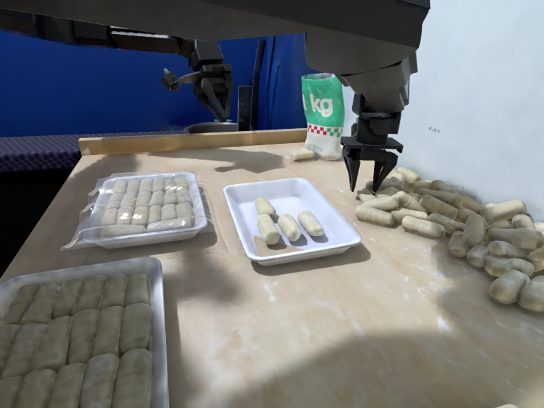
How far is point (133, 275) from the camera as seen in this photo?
0.39 metres

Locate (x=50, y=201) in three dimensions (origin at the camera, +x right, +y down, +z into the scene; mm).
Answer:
(-725, -8, 1079)

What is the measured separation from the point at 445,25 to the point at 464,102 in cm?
15.8

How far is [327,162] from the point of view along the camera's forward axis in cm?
86.8

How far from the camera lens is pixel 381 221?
0.56 m

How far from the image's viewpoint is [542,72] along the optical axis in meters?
0.49

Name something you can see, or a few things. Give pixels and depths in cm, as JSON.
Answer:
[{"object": "dough roll", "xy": [477, 260], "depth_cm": 45.2}, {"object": "food packaging", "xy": [109, 224], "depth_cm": 48.2}, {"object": "rounded oblong block", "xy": [82, 345], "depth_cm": 29.3}]

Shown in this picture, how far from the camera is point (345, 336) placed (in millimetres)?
348

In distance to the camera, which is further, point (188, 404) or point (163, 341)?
point (163, 341)

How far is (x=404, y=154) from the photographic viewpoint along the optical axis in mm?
792

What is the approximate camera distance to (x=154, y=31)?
23.6 centimetres

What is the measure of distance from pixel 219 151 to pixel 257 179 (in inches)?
9.53

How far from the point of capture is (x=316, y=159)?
0.89 meters

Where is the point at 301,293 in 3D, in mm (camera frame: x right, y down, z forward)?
(36, 110, 406)

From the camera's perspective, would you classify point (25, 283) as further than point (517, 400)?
Yes

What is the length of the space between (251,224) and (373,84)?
290 millimetres

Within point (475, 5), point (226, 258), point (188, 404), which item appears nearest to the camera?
point (188, 404)

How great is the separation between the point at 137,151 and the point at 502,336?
87.4 centimetres
